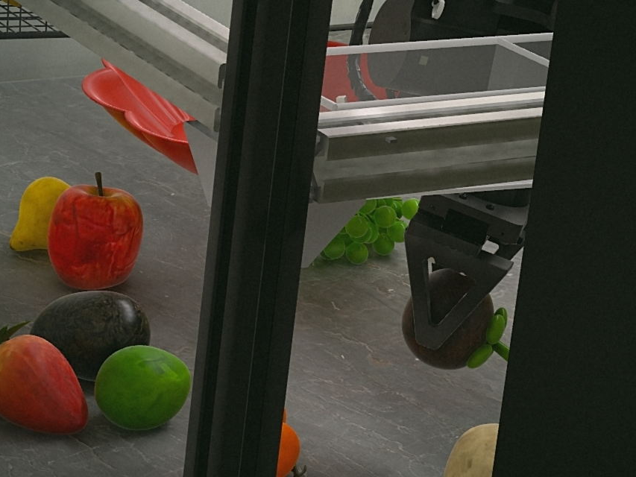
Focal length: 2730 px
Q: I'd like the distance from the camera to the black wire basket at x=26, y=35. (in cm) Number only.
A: 154
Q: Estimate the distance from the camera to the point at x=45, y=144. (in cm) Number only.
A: 226
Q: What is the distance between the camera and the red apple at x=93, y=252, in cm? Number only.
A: 196
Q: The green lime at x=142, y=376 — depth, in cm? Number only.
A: 175
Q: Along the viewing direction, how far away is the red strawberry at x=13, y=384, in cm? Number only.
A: 173
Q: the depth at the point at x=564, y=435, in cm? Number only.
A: 94
